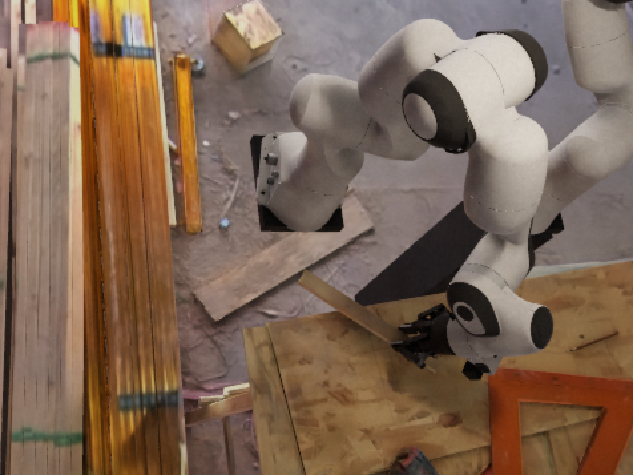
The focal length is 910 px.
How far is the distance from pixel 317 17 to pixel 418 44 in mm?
1901

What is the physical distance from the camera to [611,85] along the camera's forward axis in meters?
1.66

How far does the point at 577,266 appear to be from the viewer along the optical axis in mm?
2521

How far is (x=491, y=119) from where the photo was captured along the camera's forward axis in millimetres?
1223

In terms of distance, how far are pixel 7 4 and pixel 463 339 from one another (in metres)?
1.89

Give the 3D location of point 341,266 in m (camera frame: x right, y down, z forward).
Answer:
(0.075, 0.089, 2.760)

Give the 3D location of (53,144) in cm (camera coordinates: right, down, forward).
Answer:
(-71.7, -25.4, 245.8)

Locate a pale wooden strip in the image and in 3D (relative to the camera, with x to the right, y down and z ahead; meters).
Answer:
(375, 325), at (0.113, 0.168, 1.742)

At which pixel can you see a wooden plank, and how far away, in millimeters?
(262, 268), 2661 millimeters

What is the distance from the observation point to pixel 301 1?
3112 millimetres

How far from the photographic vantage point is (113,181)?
252.8cm

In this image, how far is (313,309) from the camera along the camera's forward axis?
2.68 meters

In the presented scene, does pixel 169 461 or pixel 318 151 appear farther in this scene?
pixel 169 461

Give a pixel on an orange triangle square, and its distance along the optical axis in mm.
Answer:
(593, 466), 1804 mm

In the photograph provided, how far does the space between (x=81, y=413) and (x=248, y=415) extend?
47.3cm

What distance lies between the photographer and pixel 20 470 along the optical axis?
2.12m

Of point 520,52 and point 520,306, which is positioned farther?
point 520,306

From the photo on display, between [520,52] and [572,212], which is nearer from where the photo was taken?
[520,52]

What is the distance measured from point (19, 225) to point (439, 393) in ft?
3.95

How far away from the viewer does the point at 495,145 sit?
1.22 metres
